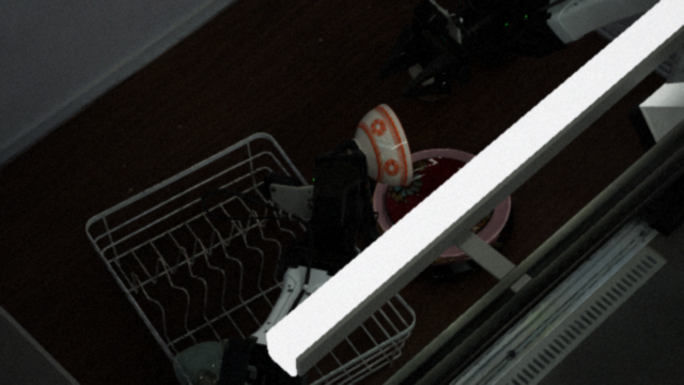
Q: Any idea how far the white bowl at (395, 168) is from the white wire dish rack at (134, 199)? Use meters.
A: about 0.40 m
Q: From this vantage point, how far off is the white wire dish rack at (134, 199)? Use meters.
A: about 2.23 m
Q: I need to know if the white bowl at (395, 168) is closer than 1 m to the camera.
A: no
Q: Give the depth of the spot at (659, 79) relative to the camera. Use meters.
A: about 2.49 m
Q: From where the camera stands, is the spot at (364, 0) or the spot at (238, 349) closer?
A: the spot at (238, 349)
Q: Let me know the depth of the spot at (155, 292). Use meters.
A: about 2.28 m
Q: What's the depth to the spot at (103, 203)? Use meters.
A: about 2.37 m
